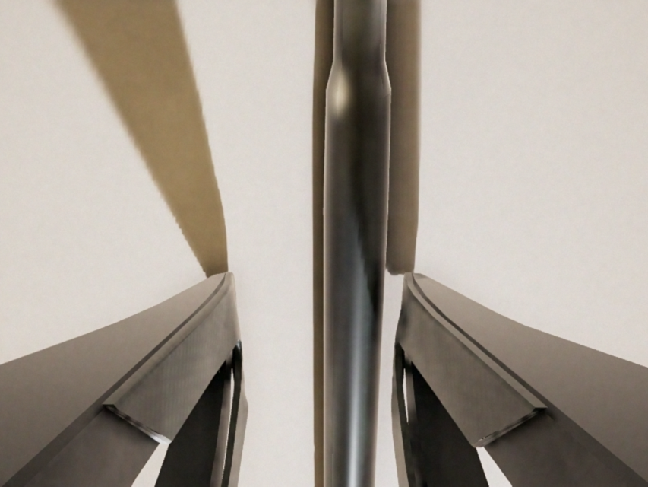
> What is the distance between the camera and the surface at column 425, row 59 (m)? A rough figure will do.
0.10
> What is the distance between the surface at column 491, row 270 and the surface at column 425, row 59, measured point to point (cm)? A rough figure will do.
4
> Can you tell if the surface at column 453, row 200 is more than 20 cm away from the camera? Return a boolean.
False
